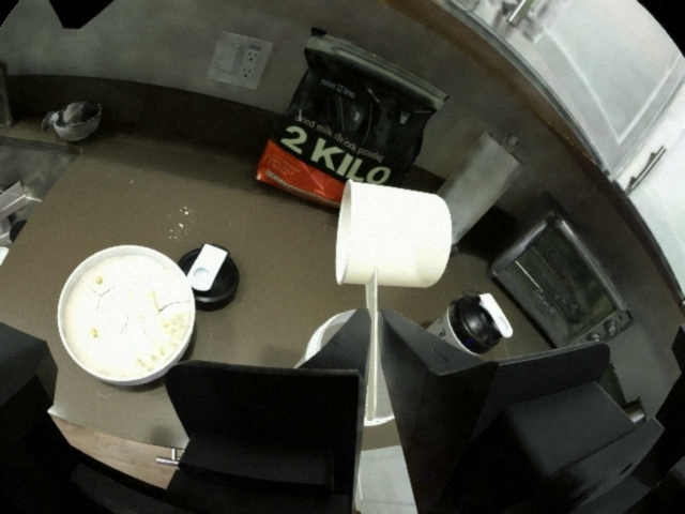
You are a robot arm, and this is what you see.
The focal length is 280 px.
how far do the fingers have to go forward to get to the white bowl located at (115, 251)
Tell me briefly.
Something like 15.9 centimeters.
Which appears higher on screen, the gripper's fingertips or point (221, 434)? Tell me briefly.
In the photo, the gripper's fingertips appear higher than point (221, 434).
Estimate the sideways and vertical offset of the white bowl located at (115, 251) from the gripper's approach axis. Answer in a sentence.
It's 28.4 centimeters left and 1.3 centimeters down.
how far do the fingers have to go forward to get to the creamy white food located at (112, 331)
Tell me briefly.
Something like 9.8 centimeters.
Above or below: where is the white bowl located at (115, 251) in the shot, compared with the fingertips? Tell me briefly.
In the shot, the white bowl located at (115, 251) is above the fingertips.
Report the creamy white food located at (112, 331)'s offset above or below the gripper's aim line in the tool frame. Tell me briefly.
8.5 centimeters down relative to the gripper axis.
